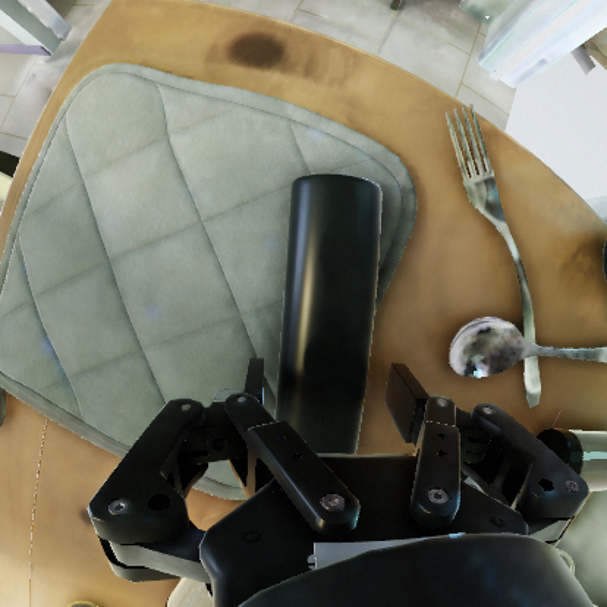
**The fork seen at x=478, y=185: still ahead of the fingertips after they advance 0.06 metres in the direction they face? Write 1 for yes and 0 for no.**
0

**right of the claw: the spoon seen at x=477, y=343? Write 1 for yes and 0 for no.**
1

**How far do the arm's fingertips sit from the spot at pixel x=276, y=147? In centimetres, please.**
12 centimetres

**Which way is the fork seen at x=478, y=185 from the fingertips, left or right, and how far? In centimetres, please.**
right: 9 centimetres

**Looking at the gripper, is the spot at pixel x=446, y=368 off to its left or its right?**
right

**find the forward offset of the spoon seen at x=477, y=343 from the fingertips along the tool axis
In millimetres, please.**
11 millimetres

